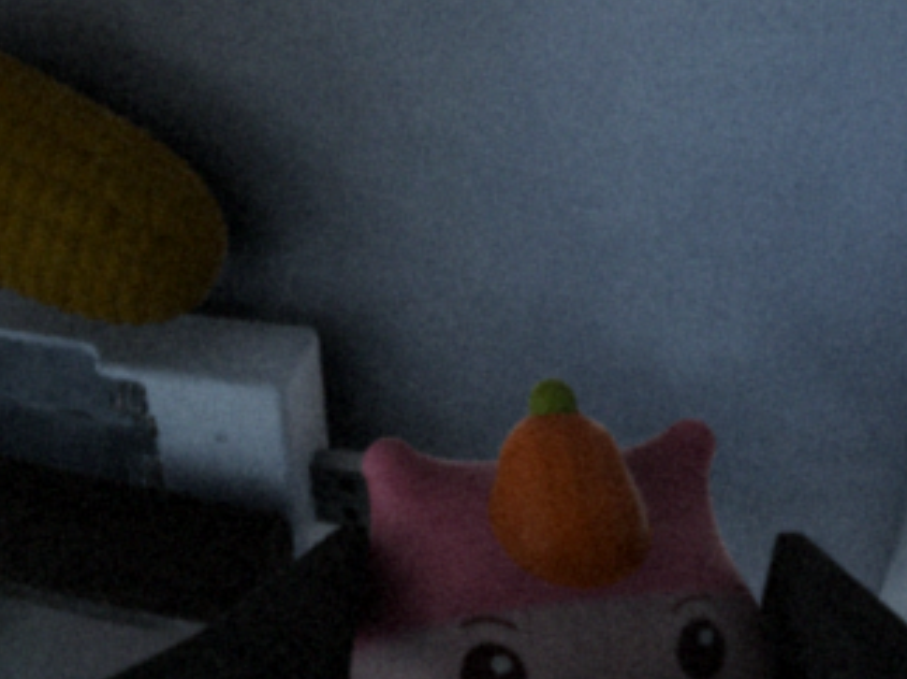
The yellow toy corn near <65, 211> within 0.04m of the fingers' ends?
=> no
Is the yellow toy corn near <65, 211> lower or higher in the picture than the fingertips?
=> higher
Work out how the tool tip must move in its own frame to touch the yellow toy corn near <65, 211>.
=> left by 0.063m, up by 0.042m and forward by 0.012m
